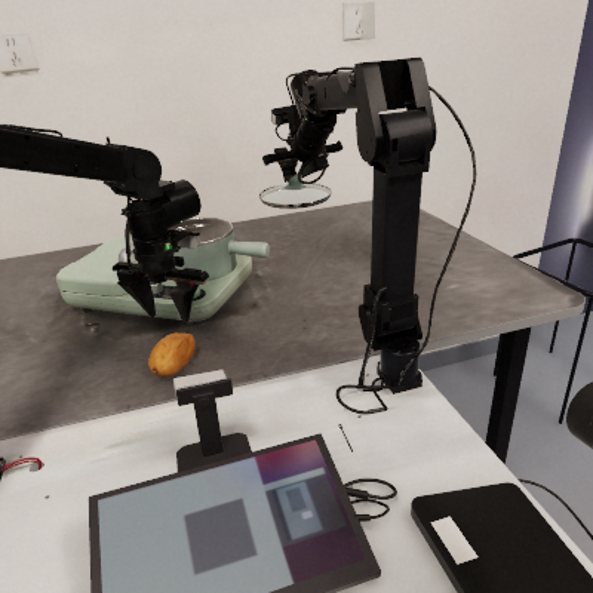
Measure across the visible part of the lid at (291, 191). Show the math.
Physical size ≈ 14.7 cm
Endpoints: (264, 191), (332, 191)
Size in pixels = 332 - 264 = 68 px
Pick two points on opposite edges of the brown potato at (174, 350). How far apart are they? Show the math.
Physical size ≈ 9.2 cm
Endpoints: (152, 372), (191, 334)
Size in pixels = √((191 - 152)² + (372 - 334)²) = 54 px
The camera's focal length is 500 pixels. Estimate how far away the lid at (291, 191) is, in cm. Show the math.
Depth = focal length × physical size / size in pixels = 500 × 14.7 / 68 = 108.1 cm
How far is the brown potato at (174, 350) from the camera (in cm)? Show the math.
Depth = focal length × physical size / size in pixels = 500 × 9.2 / 54 = 85.2 cm
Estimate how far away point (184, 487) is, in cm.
56.7
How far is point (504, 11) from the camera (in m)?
1.49
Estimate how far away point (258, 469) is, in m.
0.59
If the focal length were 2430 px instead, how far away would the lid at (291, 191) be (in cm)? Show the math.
Depth = focal length × physical size / size in pixels = 2430 × 14.7 / 68 = 525.3 cm
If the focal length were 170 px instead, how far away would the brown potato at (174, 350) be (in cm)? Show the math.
Depth = focal length × physical size / size in pixels = 170 × 9.2 / 54 = 29.0 cm
